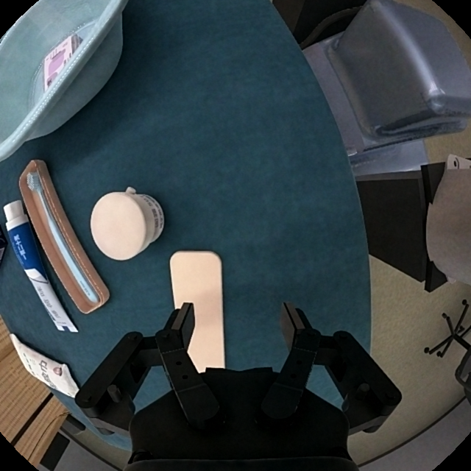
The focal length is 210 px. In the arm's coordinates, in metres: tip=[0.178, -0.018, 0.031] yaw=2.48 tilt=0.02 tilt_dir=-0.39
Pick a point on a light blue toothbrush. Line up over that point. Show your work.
Light blue toothbrush: at (83, 282)
Where the gripper would land: (237, 284)
Gap right in the picture ≈ -0.180 m
Gap up in the picture ≈ -0.005 m
Picture right, in the arm's axes = (cos(yaw), sin(yaw)) = (cos(2.48), sin(2.48)) = (-0.789, 0.614)
Picture up, in the arm's axes = (-sin(yaw), cos(yaw)) = (-0.614, -0.789)
Move = gap right * picture right + gap up * picture up = -0.180 * (-0.789, 0.614) + (-0.005) * (-0.614, -0.789) = (0.145, -0.107) m
Target = tip + move = (0.178, -0.018) + (0.145, -0.107) = (0.323, -0.125) m
Distance to move = sqrt(0.145^2 + (-0.107)^2) = 0.180 m
Lined up already (within 0.02 m)? 0.180 >= 0.02, so no
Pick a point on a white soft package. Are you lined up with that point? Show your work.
White soft package: at (59, 377)
Where the gripper would land: (237, 284)
Gap right in the picture ≈ -0.319 m
Gap up in the picture ≈ -0.207 m
Picture right, in the arm's axes = (cos(yaw), sin(yaw)) = (cos(2.48), sin(2.48)) = (-0.789, 0.614)
Picture up, in the arm's axes = (-sin(yaw), cos(yaw)) = (-0.614, -0.789)
Move = gap right * picture right + gap up * picture up = -0.319 * (-0.789, 0.614) + (-0.207) * (-0.614, -0.789) = (0.379, -0.033) m
Target = tip + move = (0.178, -0.018) + (0.379, -0.033) = (0.557, -0.051) m
Distance to move = sqrt(0.379^2 + (-0.033)^2) = 0.380 m
Lined up (within 0.02 m)? 0.380 >= 0.02, so no
